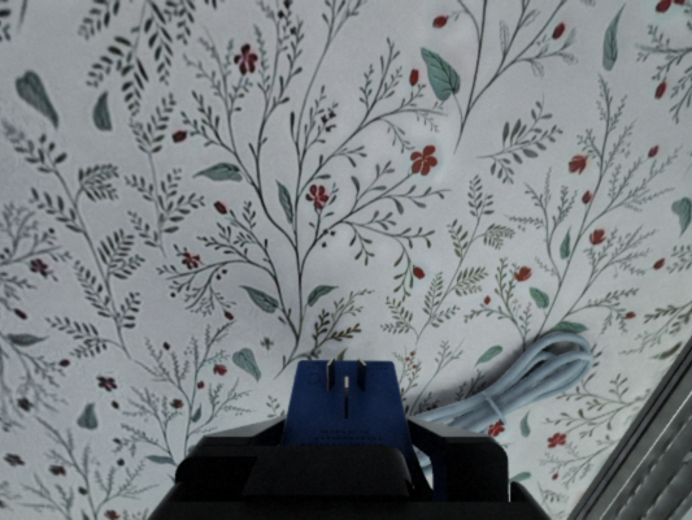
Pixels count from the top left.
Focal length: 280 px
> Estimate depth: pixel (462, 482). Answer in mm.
91 millimetres
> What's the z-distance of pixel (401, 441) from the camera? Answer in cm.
12.4 centimetres
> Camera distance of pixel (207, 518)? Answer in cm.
6.5 centimetres
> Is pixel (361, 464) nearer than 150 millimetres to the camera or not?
yes
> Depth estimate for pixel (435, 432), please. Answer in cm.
10.3 centimetres
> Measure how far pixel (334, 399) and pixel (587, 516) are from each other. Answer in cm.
40.0 centimetres
